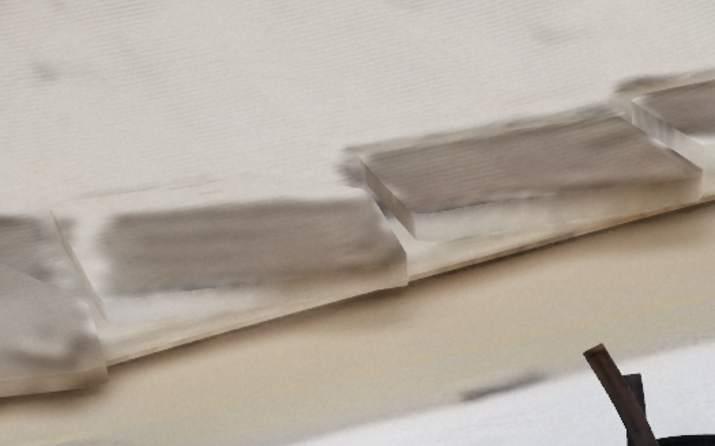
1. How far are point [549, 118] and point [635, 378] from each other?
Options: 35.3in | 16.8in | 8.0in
16.8in
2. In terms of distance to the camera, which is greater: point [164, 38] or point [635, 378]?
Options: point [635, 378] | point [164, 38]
point [164, 38]
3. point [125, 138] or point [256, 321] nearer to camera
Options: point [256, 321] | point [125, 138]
point [256, 321]
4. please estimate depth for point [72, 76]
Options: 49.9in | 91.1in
49.9in
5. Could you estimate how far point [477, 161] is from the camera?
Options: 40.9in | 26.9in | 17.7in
40.9in
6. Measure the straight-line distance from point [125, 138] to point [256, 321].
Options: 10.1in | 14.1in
10.1in
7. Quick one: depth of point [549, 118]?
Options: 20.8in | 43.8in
43.8in
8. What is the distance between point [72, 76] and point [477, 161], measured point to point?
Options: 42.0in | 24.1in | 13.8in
13.8in
